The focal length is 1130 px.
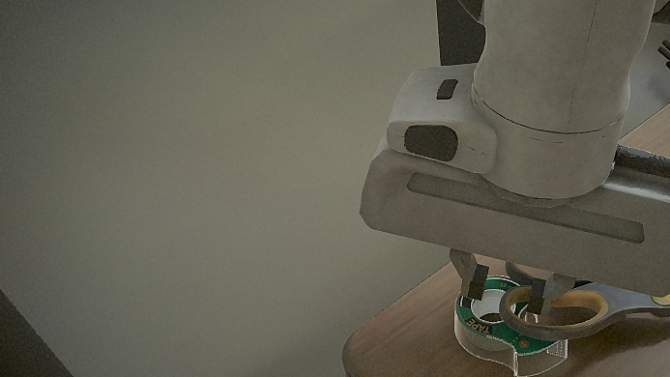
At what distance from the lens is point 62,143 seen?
2.383 m

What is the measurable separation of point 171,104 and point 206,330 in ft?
2.147

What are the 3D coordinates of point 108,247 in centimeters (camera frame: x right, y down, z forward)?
(-42.6, 11.2, 213.4)

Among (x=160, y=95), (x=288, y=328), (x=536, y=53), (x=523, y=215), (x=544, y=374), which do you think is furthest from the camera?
(x=160, y=95)

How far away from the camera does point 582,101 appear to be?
596 mm

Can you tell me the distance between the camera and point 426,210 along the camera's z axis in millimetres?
693

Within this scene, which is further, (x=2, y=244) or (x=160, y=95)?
(x=160, y=95)

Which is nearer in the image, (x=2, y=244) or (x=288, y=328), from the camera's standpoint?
(x=288, y=328)

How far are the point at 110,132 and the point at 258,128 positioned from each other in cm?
31.9

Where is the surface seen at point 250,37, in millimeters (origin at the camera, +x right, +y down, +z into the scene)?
(-193, -346, 2588)

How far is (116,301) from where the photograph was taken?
6.665ft

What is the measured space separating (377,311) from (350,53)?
2.478 feet

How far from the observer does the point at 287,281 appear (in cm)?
201.6

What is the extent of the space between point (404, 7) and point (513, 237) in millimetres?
1969

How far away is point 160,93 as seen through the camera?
8.110 ft

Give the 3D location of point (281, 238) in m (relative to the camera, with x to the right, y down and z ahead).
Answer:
(-0.099, 0.092, 2.098)

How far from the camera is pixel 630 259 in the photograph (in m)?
0.670

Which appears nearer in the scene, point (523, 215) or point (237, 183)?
point (523, 215)

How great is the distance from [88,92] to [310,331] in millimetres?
894

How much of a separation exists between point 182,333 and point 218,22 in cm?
94.1

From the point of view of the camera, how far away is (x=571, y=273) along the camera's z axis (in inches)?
27.15

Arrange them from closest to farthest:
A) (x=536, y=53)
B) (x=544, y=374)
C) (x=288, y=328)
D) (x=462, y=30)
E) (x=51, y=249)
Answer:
(x=536, y=53) → (x=544, y=374) → (x=462, y=30) → (x=288, y=328) → (x=51, y=249)

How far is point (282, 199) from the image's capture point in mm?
2175
